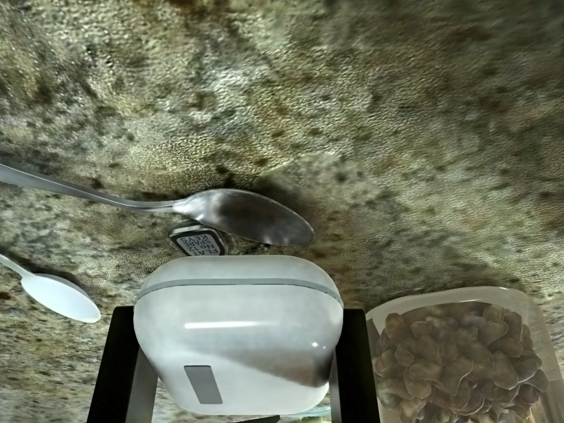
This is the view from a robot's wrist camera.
Do we move right or left to line up with the silver spoon seen at (218, 210)?
left
Do we move right or left to line up with the white plastic spoon seen at (64, 290)?
left
What's the forward offset of the white plastic spoon seen at (64, 290) from the fingertips along the tool axis, in centimeters?
11.7cm
how far till the fingertips are even with the silver spoon seen at (218, 210)
[centimeters]
10.1cm
